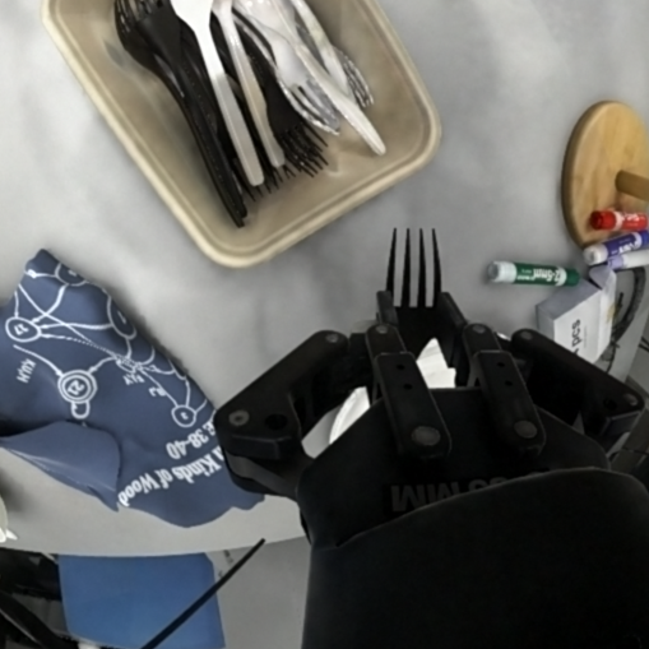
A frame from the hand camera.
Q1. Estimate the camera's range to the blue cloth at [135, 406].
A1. That's 27.3 centimetres.

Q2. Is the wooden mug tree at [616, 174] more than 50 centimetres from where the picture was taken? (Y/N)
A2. N.

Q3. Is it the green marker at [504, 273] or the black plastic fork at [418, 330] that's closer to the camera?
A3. The black plastic fork is closest.

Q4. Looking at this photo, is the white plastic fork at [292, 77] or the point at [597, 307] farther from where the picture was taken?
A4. The point at [597, 307], it's more distant.

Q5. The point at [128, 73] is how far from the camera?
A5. Roughly 14.0 centimetres from the viewpoint.

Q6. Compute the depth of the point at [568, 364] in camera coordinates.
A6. The depth is 9.8 centimetres.

